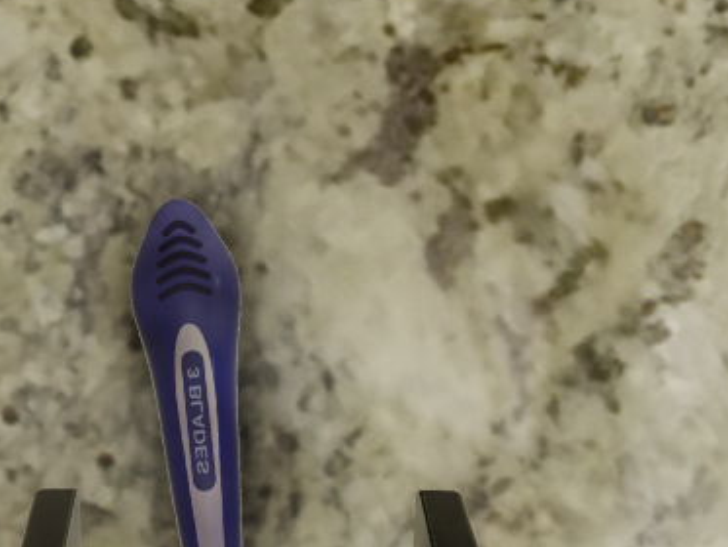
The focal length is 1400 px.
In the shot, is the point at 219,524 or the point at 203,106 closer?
the point at 219,524

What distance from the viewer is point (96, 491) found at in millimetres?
267

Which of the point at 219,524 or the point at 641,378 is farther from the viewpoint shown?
the point at 641,378

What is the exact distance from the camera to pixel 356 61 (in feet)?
0.91

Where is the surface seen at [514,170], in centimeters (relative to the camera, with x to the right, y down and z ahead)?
(2.9, -2.0, 27.9)

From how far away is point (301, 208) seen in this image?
274 mm

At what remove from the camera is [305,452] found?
10.69 inches

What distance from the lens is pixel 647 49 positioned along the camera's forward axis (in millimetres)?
283

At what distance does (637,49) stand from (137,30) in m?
0.10

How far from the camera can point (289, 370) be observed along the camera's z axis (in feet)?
0.89

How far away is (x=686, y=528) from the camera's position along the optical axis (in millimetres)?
278

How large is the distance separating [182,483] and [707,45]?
0.13 metres

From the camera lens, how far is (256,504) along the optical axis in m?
0.27

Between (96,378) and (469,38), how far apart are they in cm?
9.9

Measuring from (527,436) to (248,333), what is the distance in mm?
58

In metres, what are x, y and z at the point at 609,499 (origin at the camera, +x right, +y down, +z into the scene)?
(0.047, 0.044, 0.277)

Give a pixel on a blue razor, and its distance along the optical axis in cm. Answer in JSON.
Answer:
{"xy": [198, 292], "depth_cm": 25.7}
